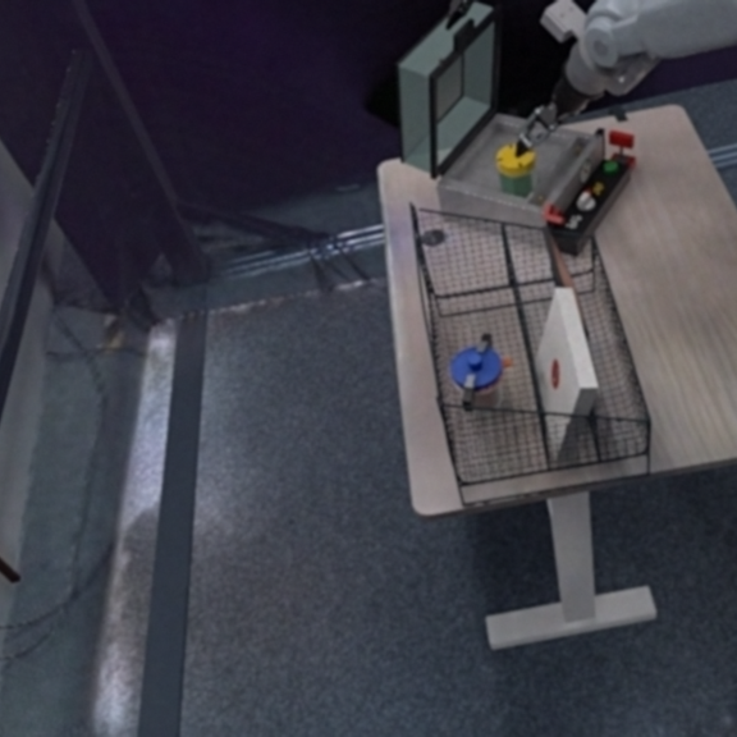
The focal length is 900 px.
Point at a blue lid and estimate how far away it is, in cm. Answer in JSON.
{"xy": [462, 366], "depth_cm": 121.1}
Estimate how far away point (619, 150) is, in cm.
157.6
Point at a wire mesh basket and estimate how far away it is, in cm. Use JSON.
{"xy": [539, 412], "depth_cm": 106.7}
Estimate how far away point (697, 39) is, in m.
1.004
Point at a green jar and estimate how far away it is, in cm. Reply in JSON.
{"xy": [518, 188], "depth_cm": 147.7}
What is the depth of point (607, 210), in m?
1.527
